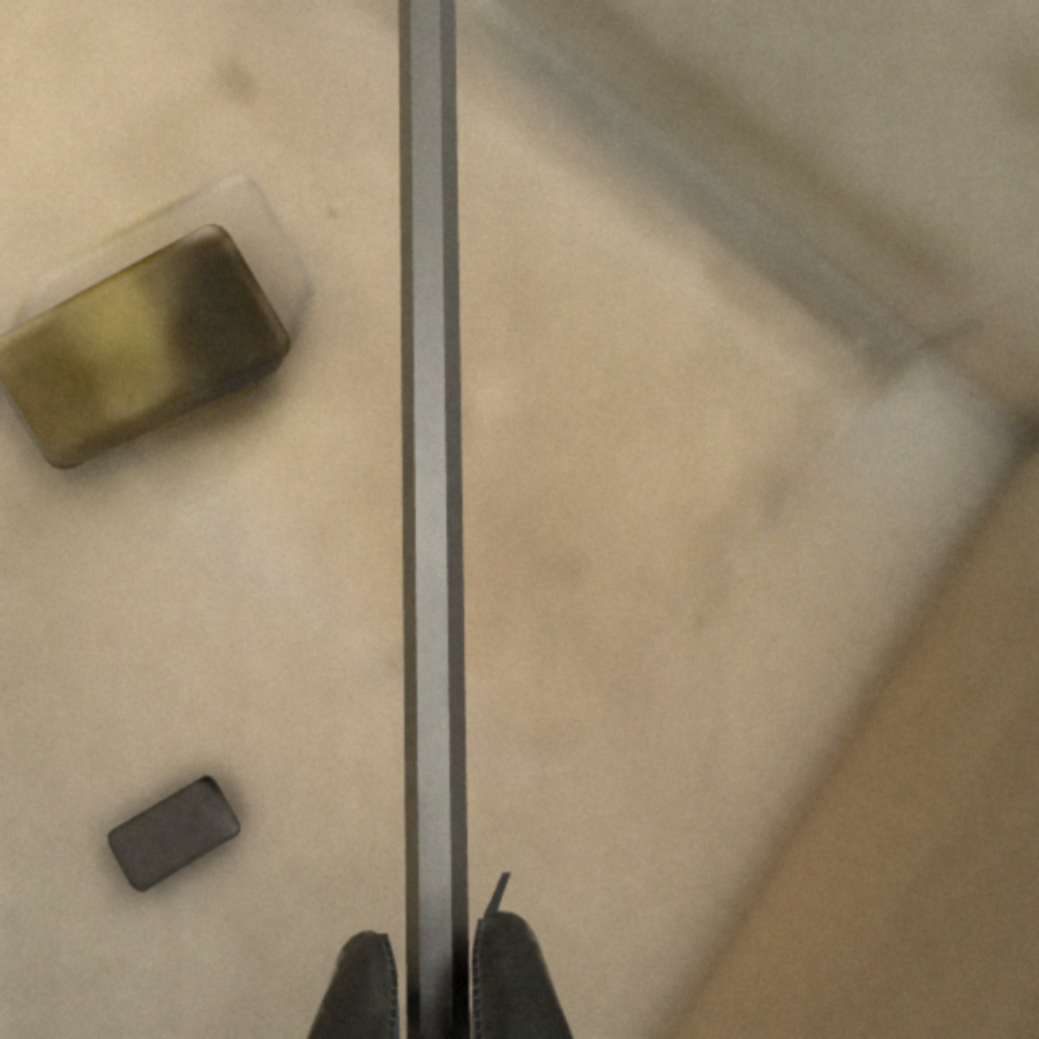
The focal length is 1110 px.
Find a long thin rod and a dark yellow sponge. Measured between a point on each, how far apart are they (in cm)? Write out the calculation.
Long thin rod: pixel (431, 283), depth ≈ 10.6 cm
Dark yellow sponge: pixel (67, 387), depth ≈ 31.1 cm
Difference in the image plane ≈ 11.9 cm
Depth difference = 31.1 - 10.6 = 20.5 cm
Distance = √(difference in the image plane² + depth difference²) = √(11.9² + 20.5²) = 23.7 cm
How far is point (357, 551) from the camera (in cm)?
35.5
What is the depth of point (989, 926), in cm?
22.7
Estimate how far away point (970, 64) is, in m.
0.33
